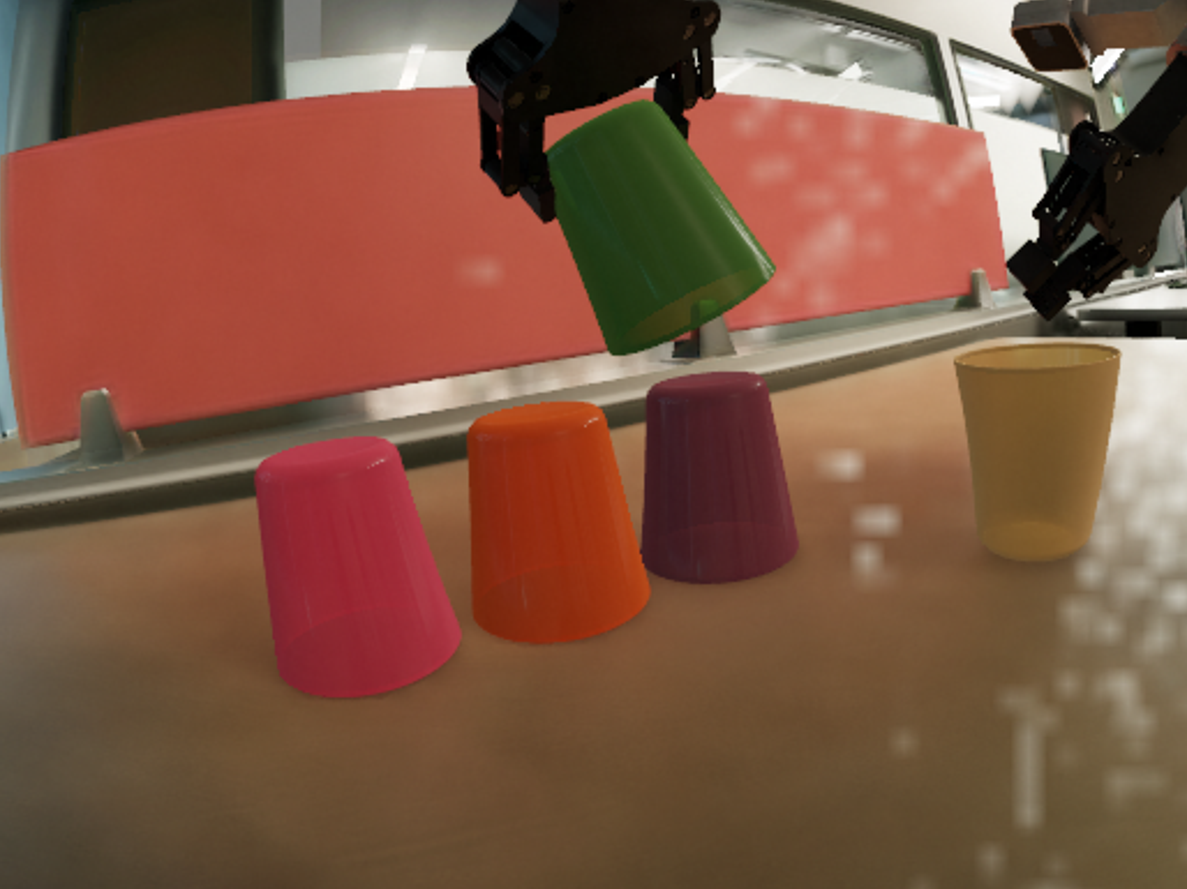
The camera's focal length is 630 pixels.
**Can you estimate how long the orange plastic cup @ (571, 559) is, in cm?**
9.8 cm.

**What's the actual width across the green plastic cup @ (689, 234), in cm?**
6.4 cm.

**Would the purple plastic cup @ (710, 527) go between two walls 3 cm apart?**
Nope.

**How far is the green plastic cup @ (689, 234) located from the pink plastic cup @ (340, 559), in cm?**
16.8 cm.

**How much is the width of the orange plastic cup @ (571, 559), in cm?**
6.4 cm.

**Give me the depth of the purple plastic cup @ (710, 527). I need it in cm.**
26.0 cm.

